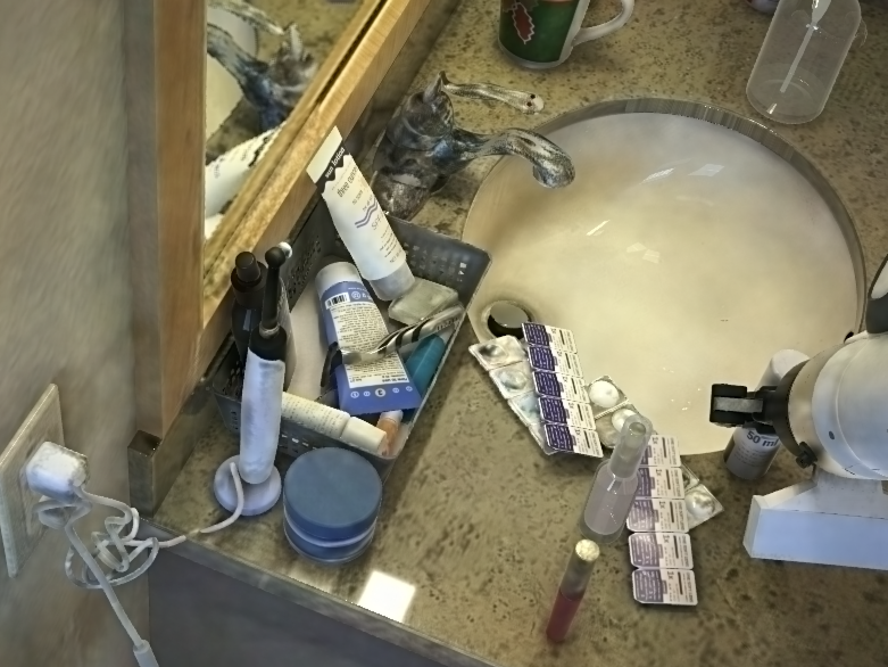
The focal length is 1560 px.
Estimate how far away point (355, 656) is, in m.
1.244
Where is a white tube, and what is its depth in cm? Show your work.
Position in the image: (365, 221)
Edge pixels: (320, 147), (400, 296)
Apparent size = √((400 - 320)² + (296 - 147)²) = 169 px
Actual size ≈ 14.3 cm
Depth = focal length × actual size / apparent size = 1560 × 14.3 / 169 = 132.0 cm
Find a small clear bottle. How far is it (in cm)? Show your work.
Position in the image: (610, 504)
Edge pixels: (586, 495), (629, 511)
Apparent size = √((629 - 586)² + (511 - 495)²) = 46 px
Actual size ≈ 3.3 cm
Depth = focal length × actual size / apparent size = 1560 × 3.3 / 46 = 111.9 cm
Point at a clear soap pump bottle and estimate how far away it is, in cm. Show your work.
Position in the image: (798, 67)
Edge pixels: (764, 39), (840, 70)
Apparent size = √((840 - 764)² + (70 - 39)²) = 82 px
Actual size ≈ 7.4 cm
Depth = focal length × actual size / apparent size = 1560 × 7.4 / 82 = 140.8 cm
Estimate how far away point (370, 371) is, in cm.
122.6
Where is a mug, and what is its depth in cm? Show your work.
Position in the image: (523, 24)
Edge pixels: (498, 34), (607, 34)
Apparent size = 607 - 498 = 109 px
Actual size ≈ 10.3 cm
Depth = focal length × actual size / apparent size = 1560 × 10.3 / 109 = 147.4 cm
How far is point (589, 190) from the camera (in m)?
1.553
